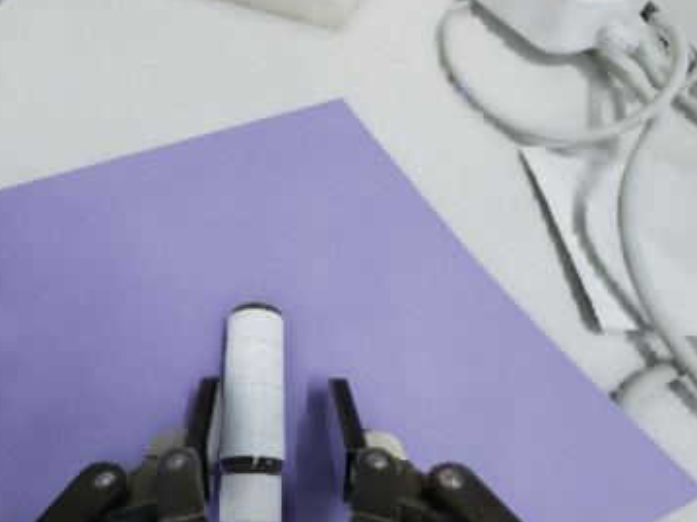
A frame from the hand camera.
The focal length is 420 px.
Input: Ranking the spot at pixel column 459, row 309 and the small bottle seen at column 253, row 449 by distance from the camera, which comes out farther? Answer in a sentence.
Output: For the spot at pixel column 459, row 309 versus the small bottle seen at column 253, row 449, the deeper object is the spot at pixel column 459, row 309.
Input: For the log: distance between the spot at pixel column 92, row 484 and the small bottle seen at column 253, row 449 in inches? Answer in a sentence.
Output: From the spot at pixel column 92, row 484 to the small bottle seen at column 253, row 449 it is 2.1 in.
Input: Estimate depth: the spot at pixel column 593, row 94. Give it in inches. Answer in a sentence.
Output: The spot at pixel column 593, row 94 is at a depth of 13.4 in.
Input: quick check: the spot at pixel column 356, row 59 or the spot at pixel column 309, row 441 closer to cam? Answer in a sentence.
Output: Out of the spot at pixel column 356, row 59 and the spot at pixel column 309, row 441, closest to the camera is the spot at pixel column 309, row 441.
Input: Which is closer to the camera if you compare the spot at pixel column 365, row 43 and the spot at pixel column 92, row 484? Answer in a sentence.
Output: The nearer to the camera, of the spot at pixel column 365, row 43 and the spot at pixel column 92, row 484, is the spot at pixel column 92, row 484.
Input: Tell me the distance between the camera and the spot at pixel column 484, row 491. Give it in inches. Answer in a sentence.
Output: In camera coordinates, the spot at pixel column 484, row 491 has a depth of 4.8 in.
